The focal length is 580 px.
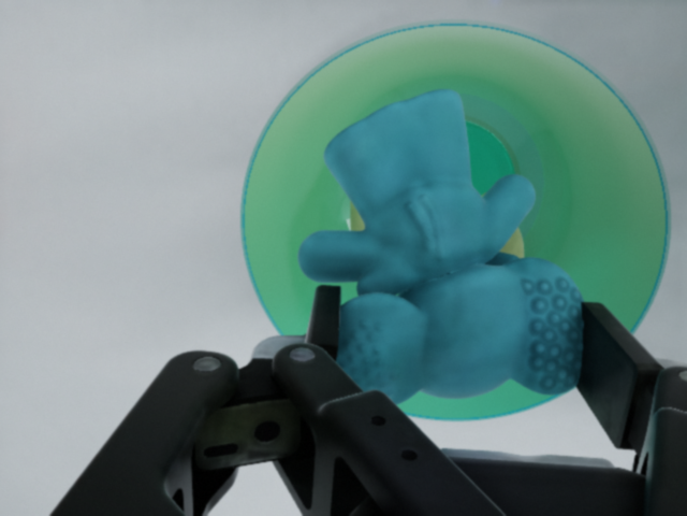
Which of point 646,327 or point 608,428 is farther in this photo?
point 646,327

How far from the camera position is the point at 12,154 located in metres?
0.323

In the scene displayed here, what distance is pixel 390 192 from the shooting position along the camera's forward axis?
160 mm

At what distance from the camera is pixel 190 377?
0.108m

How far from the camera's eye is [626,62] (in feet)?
0.810

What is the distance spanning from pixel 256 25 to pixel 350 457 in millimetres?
233

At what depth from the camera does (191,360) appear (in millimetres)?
113

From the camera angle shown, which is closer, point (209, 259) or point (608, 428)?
point (608, 428)

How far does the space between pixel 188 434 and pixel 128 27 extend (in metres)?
0.248

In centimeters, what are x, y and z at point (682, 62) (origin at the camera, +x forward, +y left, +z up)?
(24.3, -14.2, 8.2)

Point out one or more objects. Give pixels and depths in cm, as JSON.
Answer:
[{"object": "light blue toy", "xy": [486, 326], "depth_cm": 14.8}]

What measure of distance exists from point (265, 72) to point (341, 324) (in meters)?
0.170

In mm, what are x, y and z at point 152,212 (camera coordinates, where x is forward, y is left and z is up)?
(320, 105, 25)

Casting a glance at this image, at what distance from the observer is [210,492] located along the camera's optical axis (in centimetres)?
11.2

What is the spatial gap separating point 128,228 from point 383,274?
0.217m

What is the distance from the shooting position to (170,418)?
0.316 ft

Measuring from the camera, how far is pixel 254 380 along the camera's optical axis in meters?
0.118

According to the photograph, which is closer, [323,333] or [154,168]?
[323,333]
